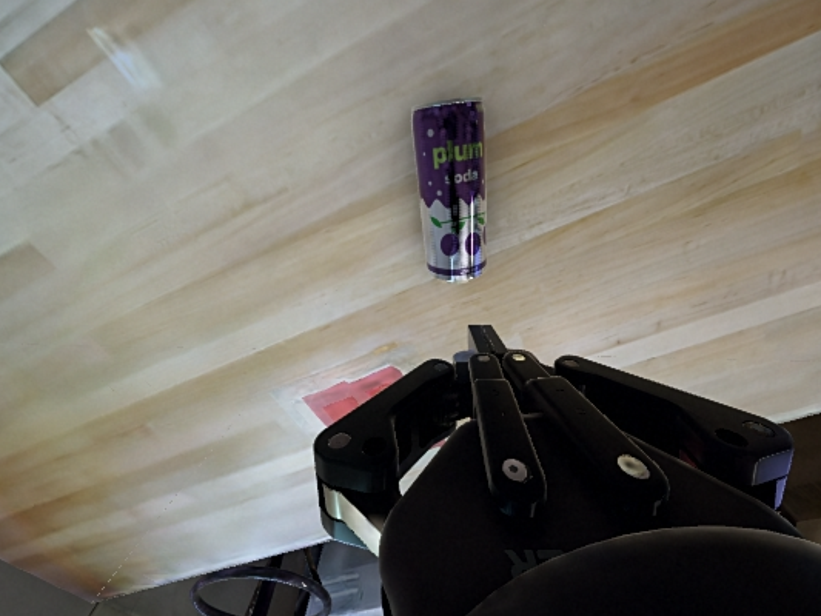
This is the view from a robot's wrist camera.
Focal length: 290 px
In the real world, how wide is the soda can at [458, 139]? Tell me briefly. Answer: Somewhere near 50 mm.
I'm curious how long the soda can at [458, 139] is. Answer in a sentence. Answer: I'd say 130 mm.
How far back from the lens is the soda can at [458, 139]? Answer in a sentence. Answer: Its depth is about 194 mm.
